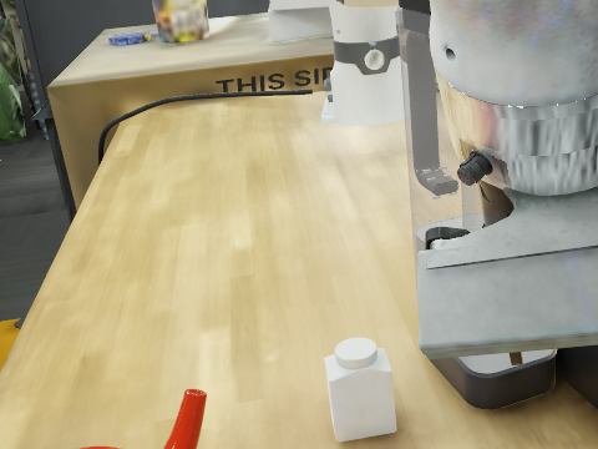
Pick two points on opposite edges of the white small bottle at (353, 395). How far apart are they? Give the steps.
True span: about 4.7 cm
Endpoints: (329, 399), (393, 390)
Span in the image = sqrt((393 - 329)^2 + (399 - 390)^2) = 65 px
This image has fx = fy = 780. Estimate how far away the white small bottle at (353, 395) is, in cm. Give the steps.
Distance from the camera = focal length * true span / span in the image = 780 * 4.7 / 65 = 56.4 cm
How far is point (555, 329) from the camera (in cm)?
26.9
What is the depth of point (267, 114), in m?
1.488
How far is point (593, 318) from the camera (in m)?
0.268
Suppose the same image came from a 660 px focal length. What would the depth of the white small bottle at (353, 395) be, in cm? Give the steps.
Distance from the camera = focal length * true span / span in the image = 660 * 4.7 / 65 = 47.7 cm
